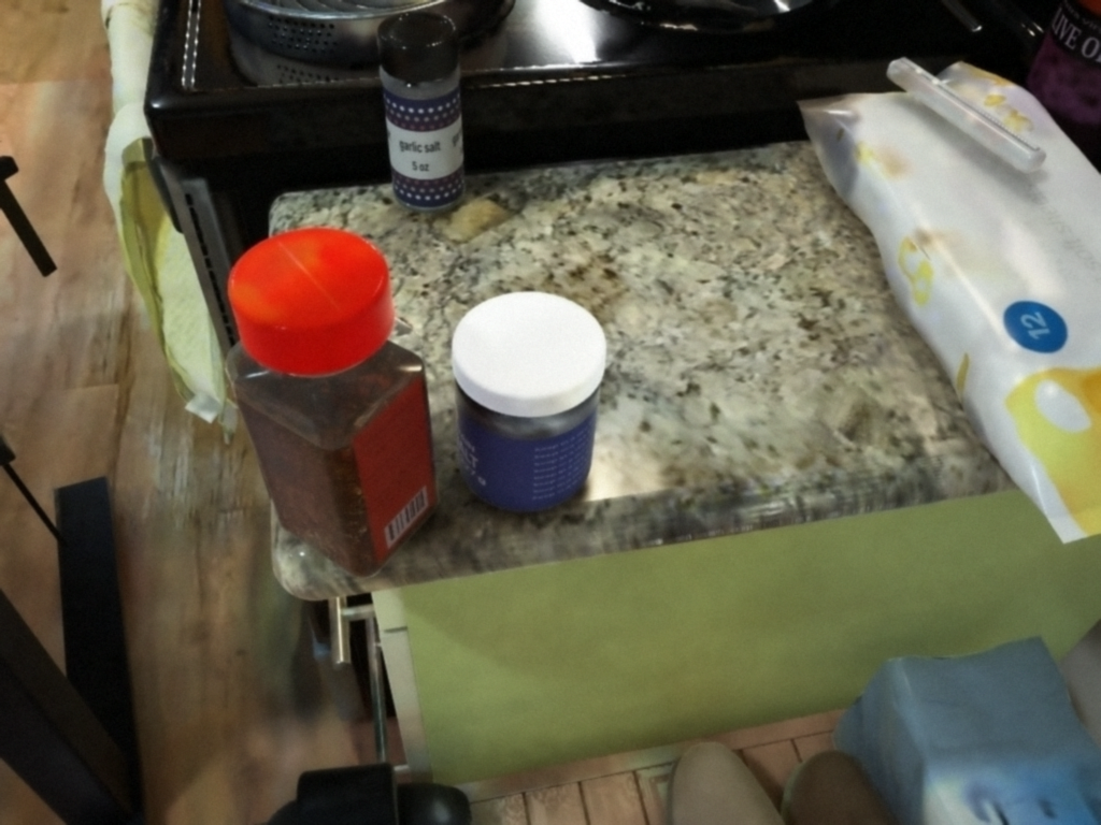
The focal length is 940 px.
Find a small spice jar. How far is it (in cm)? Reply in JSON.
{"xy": [424, 162], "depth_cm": 55.5}
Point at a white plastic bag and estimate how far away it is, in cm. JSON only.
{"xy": [996, 233], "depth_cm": 50.2}
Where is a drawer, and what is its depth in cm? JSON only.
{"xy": [376, 697], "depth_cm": 89.2}
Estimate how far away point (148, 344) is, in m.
1.69
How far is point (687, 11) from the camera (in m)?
0.74
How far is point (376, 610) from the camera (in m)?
0.56
